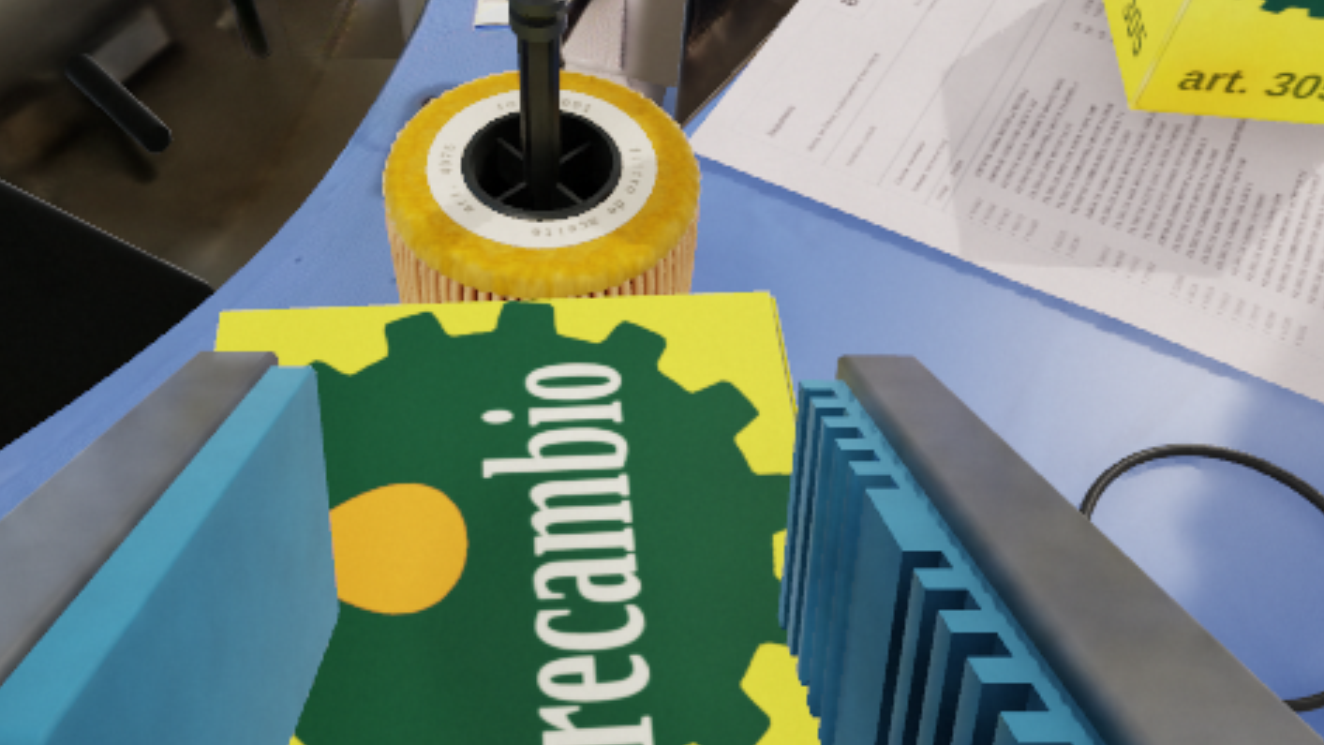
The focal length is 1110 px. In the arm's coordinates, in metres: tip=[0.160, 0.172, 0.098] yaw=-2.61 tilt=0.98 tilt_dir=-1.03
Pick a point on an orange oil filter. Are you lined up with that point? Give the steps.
Orange oil filter: pixel (462, 198)
Going straight down, the gripper lands at: (562, 675)
Offset right in the image ≈ -0.022 m
Offset up in the image ≈ 0.123 m
Image right, in the arm's axes = (cos(yaw), sin(yaw)) = (cos(-2.61), sin(-2.61)) = (-0.862, -0.507)
Image up, in the arm's axes = (-sin(yaw), cos(yaw)) = (0.507, -0.862)
Move = offset right × image right + offset up × image up = -0.022 × (-0.862, -0.507) + 0.123 × (0.507, -0.862) = (0.081, -0.095) m
Goal = tip + move = (0.160, 0.172) + (0.081, -0.095) = (0.241, 0.077) m
Length of the move = √(0.081² + (-0.095)²) = 0.125 m
Lined up (within 0.02 m)? 0.125 ≥ 0.02, so no
